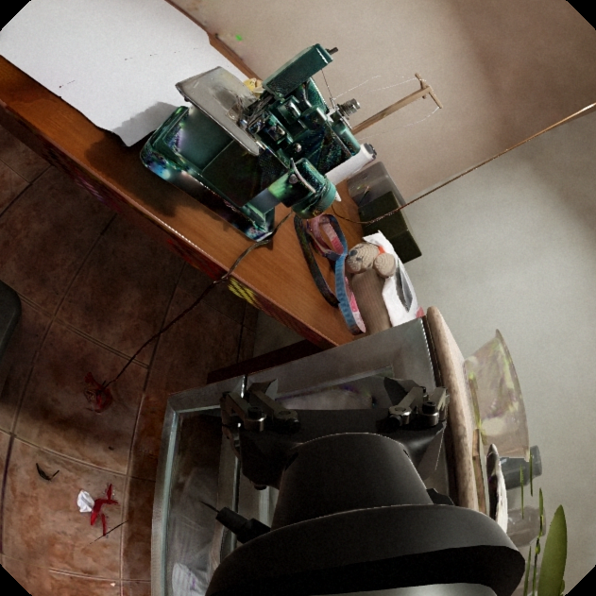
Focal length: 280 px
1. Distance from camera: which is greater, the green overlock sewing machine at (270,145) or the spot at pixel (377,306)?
spot at pixel (377,306)
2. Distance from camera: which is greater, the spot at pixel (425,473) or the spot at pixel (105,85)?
spot at pixel (105,85)
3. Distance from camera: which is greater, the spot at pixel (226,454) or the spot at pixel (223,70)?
spot at pixel (226,454)
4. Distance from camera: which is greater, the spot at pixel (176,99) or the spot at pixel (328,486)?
spot at pixel (176,99)
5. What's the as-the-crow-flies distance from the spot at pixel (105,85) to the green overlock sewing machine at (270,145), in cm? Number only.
26.1
